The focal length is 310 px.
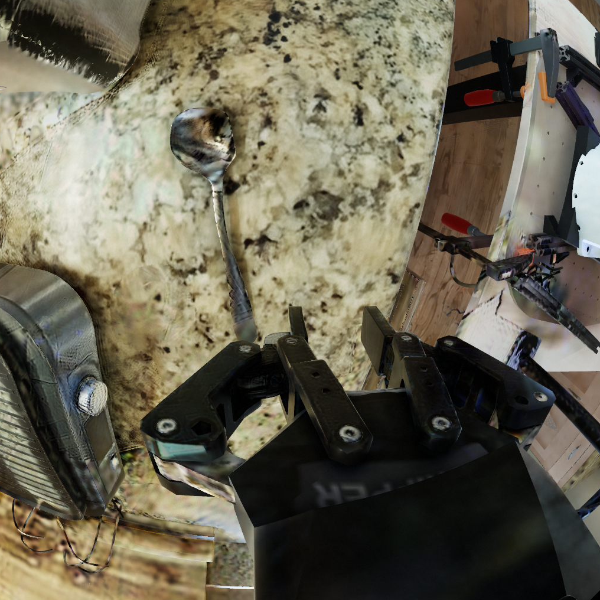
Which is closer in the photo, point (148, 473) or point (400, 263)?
point (400, 263)

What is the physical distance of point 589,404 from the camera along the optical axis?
99.1 cm

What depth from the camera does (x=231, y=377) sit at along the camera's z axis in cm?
9.9

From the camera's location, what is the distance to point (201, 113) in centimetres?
16.5

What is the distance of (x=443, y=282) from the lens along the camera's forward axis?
1.343 metres

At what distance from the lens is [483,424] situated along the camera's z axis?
0.262ft

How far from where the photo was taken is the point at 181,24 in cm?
14.2

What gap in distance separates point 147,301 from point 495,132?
4.988 feet

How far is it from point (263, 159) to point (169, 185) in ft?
0.227

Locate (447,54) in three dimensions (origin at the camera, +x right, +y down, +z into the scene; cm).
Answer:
(12.6, -19.5, 17.5)

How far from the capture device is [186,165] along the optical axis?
0.596ft

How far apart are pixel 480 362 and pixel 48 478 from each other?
13.98 inches

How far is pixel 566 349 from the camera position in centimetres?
47.2

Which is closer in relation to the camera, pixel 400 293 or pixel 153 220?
pixel 153 220

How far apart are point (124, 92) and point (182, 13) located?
73 millimetres

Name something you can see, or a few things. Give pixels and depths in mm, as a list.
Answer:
- steel spoon (196, 150): 184 mm
- wire rack (88, 557): 243 mm

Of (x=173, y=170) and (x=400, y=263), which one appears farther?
(x=400, y=263)

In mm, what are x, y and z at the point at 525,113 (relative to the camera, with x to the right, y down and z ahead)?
(316, -245, 289)
